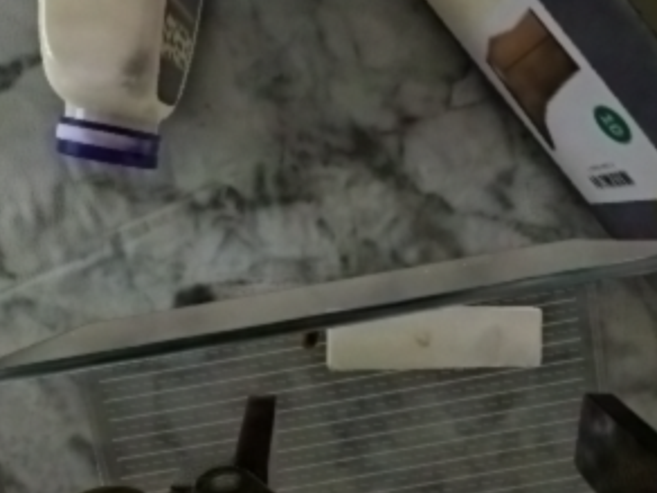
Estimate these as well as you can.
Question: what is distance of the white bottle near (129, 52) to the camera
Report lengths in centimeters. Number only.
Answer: 21.7

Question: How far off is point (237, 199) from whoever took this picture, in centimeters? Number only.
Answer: 28.5

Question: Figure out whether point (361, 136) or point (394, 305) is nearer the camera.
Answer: point (394, 305)

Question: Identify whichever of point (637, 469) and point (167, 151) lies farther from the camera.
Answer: point (167, 151)

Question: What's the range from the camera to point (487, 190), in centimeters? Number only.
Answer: 29.0

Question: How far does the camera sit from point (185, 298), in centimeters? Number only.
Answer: 28.5

